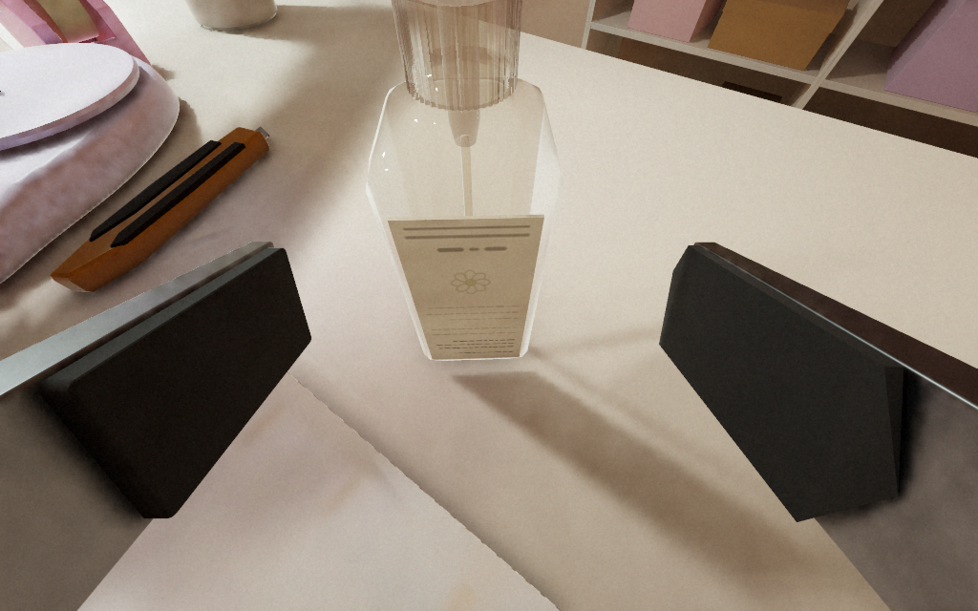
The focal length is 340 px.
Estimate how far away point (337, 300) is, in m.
0.18
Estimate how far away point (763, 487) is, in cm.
13.1
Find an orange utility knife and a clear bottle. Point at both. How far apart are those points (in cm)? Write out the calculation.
Orange utility knife: pixel (127, 233), depth ≈ 18.3 cm
Clear bottle: pixel (439, 210), depth ≈ 8.2 cm
Offset across the image ≈ 18.3 cm
Depth offset = 18.3 − 8.2 = 10.1 cm
Distance = √(offset across the image² + depth offset²) = √(18.3² + 10.1²) = 20.9 cm
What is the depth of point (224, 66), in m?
0.33
